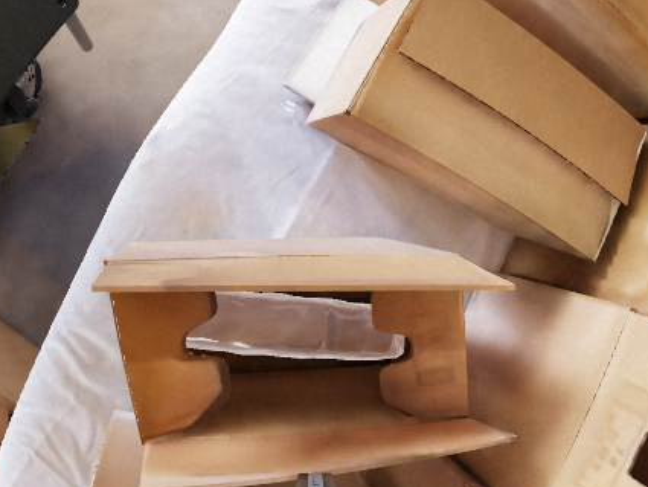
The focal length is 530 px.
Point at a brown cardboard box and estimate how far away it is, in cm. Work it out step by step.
Position in the image: (380, 408)
Opposite edges: (125, 369), (466, 345)
Apparent span = sqrt((466 - 125)^2 + (369 - 345)^2) = 342 px
Actual span: about 17.3 cm
Distance = focal length * actual span / apparent span = 530 * 17.3 / 342 = 26.8 cm
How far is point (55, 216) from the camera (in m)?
0.885
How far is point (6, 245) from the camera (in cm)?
87.1
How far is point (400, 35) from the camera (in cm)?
23.3
